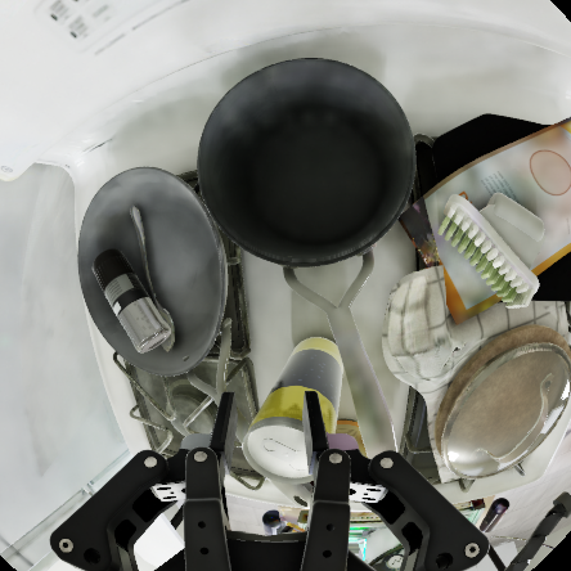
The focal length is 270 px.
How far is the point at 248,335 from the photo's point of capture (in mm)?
292

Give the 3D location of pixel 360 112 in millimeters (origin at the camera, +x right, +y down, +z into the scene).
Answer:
(70, -156, 203)

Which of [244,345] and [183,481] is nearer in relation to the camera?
[183,481]

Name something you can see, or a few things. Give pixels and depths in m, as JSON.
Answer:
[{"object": "glass lid", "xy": [495, 422], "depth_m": 0.168}, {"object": "spoon", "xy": [138, 226], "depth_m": 0.260}, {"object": "checked cloth", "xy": [418, 344], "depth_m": 0.196}, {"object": "dark pan", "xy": [288, 142], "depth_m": 0.250}, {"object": "cylindrical container", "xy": [120, 284], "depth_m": 0.237}, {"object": "scrubbing brush", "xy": [516, 247], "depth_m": 0.139}]

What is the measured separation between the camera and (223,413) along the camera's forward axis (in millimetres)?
108

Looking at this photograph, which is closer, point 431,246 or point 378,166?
point 431,246

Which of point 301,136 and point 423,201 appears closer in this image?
point 423,201

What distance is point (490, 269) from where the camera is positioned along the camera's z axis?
0.16m

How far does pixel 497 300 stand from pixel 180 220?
30.2 centimetres

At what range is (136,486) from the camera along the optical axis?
0.06m

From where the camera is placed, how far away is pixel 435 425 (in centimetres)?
21.6

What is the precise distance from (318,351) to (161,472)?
0.18m

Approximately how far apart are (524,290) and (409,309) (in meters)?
0.10

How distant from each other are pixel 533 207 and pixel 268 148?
254 millimetres

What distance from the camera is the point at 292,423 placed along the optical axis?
0.455 feet

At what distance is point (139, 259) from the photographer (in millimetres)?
272

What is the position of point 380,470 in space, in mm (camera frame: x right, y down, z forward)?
(34, 65, 76)

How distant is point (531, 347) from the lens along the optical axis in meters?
0.16
